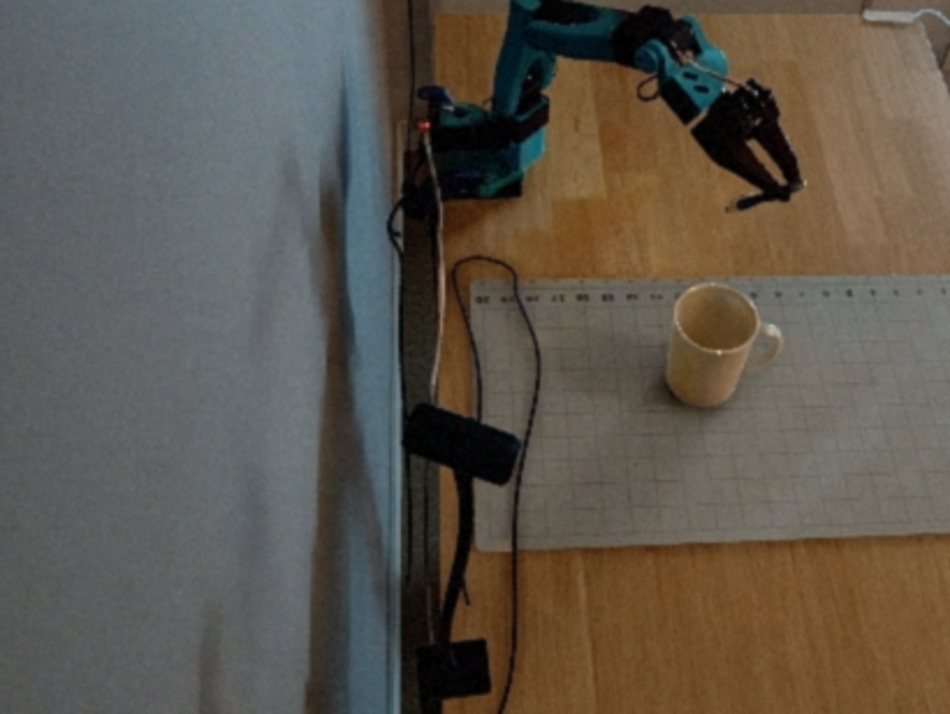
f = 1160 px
Any idea how wide the mug at pixel x=703, y=328 is? Measure in inches. Format: JSON
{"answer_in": 4.4}
need distance the grey cutting mat at pixel x=895, y=367 to the mug at pixel x=703, y=328
Measure in inches. Format: JSON
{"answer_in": 8.0}
